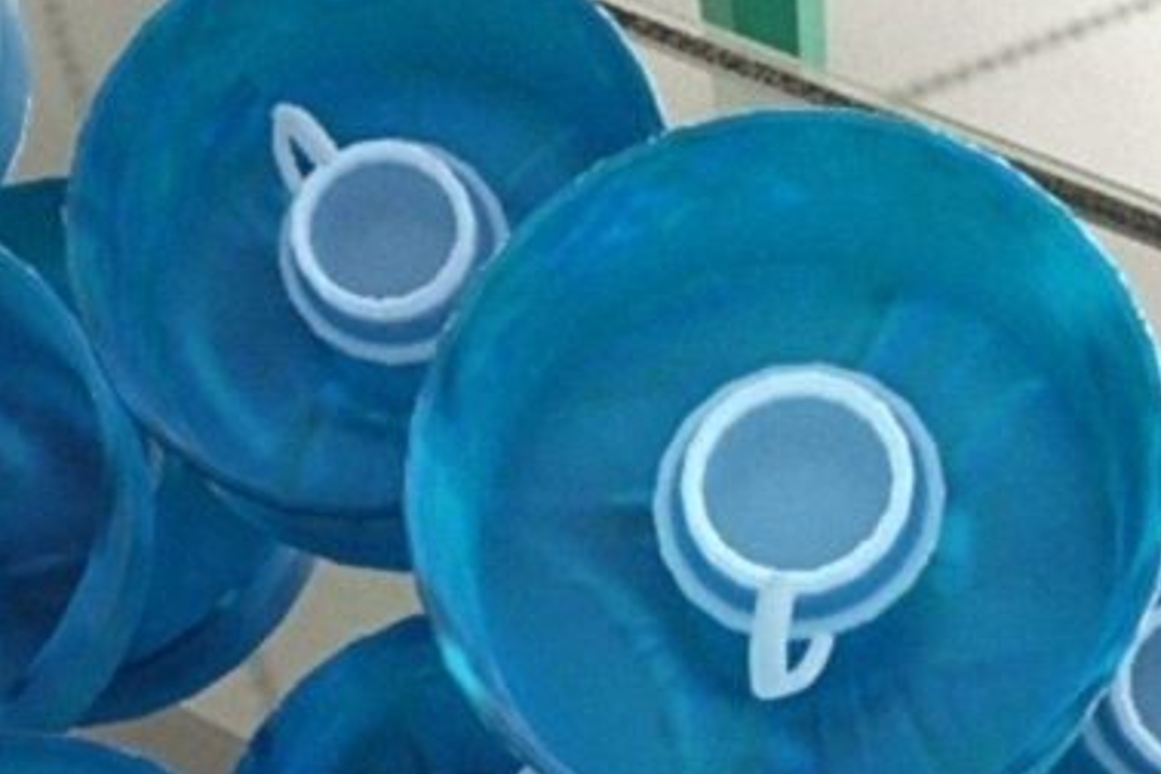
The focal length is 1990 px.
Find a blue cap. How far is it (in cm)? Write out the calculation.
Position in the image: (732, 572)
Edges: (500, 248), (1084, 726)
Size in the image = √((1084 − 500)² + (726 − 248)²) = 755 px
Actual size ≈ 5.7 cm
Distance from the camera = focal length × actual size ÷ size in the image = 1990 × 5.7 ÷ 755 = 15.0 cm
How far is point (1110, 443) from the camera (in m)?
0.161
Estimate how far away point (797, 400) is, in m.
0.153
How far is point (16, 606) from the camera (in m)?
0.197
